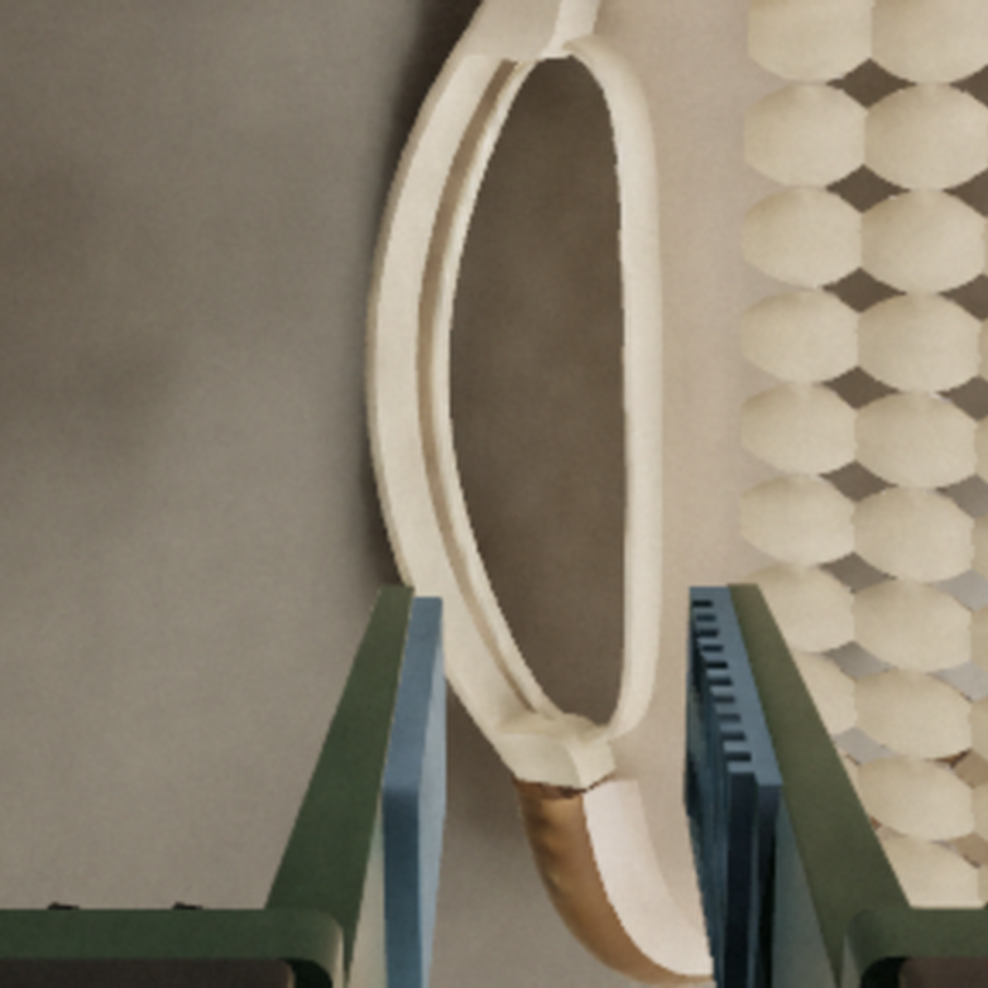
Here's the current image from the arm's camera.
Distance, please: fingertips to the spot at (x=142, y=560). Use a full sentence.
The separation between the fingertips and the spot at (x=142, y=560) measures 7.0 centimeters.
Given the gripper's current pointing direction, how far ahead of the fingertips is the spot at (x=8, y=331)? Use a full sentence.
Ignoring sideways offset, the spot at (x=8, y=331) is ahead of the fingertips along the gripper's axis by 2.6 centimeters.
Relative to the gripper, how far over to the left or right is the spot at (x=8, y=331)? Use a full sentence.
To be in line with the spot at (x=8, y=331), the fingertips should slide 6.2 centimeters to the left.
